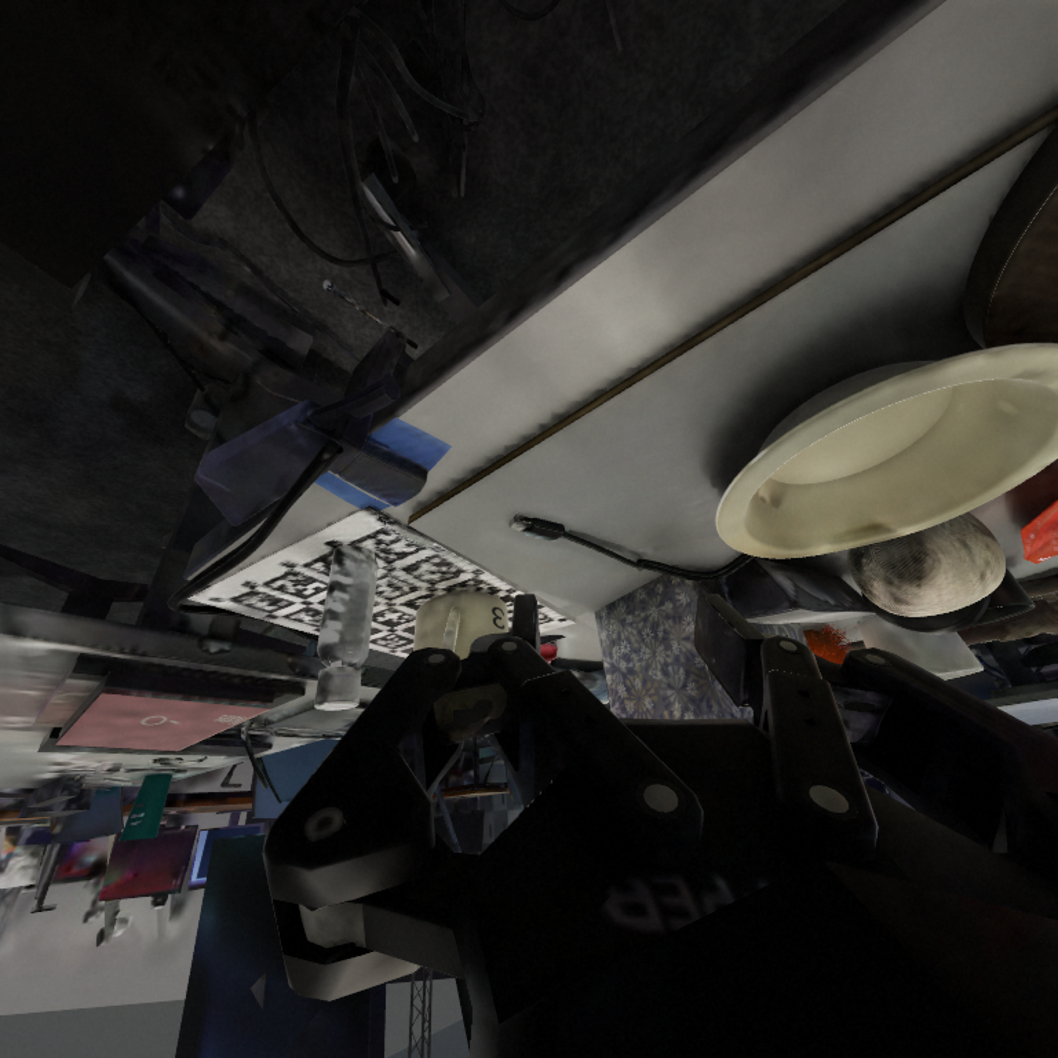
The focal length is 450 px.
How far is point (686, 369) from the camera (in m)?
0.20
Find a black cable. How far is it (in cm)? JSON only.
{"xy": [539, 525], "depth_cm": 28.5}
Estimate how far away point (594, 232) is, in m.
0.17
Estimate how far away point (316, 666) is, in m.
0.59
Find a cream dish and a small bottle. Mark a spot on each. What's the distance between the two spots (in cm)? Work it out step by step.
Cream dish: at (849, 469), depth: about 26.9 cm
Small bottle: at (345, 588), depth: about 29.4 cm
Offset in the image plane: about 32.3 cm
Depth offset = 29.4 - 26.9 = 2.5 cm
Straight-line distance = sqrt(offset in the image plane^2 + depth offset^2) = sqrt(32.3^2 + 2.5^2) = 32.4 cm
